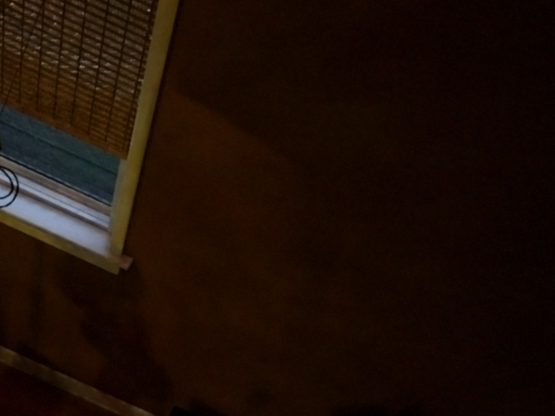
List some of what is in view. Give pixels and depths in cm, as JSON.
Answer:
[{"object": "brown woven window blinds", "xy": [111, 124], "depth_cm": 120.0}]

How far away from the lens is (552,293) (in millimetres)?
1167

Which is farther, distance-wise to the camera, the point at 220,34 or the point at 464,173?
the point at 464,173

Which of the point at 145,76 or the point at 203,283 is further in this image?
the point at 203,283

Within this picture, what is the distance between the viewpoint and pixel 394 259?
1.218m

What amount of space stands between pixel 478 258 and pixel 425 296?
0.186 meters

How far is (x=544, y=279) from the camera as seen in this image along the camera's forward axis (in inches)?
45.15

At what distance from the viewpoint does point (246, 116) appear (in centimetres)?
106.9

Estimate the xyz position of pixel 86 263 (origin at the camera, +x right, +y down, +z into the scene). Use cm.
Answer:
(-62.6, 18.1, 153.1)

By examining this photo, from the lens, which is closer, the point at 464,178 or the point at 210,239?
the point at 464,178

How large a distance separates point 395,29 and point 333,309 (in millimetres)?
810

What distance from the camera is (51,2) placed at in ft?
3.432

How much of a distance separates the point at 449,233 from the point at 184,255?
2.423 feet

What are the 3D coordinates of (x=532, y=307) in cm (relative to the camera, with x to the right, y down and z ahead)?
(64.1, 25.0, 120.7)

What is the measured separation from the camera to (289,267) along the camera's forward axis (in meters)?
1.324

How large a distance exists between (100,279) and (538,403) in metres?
1.323

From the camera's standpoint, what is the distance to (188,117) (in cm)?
110.6

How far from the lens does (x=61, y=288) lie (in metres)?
1.648
